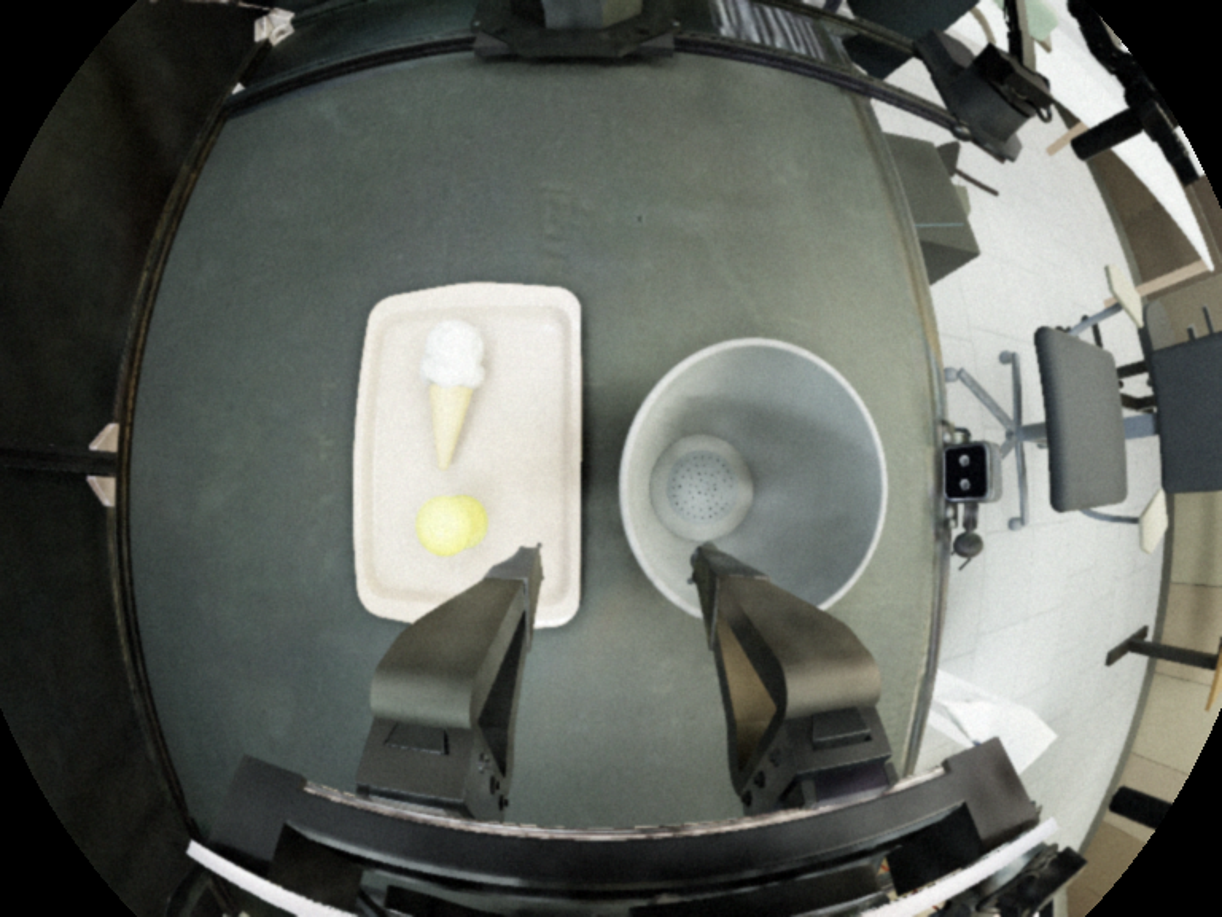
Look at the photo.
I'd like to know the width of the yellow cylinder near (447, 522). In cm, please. 3 centimeters.
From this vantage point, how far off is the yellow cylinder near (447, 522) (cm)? 23 centimeters.
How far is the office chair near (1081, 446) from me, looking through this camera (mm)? 680 millimeters.
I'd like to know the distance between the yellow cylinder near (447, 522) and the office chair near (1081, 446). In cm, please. 131 centimeters.
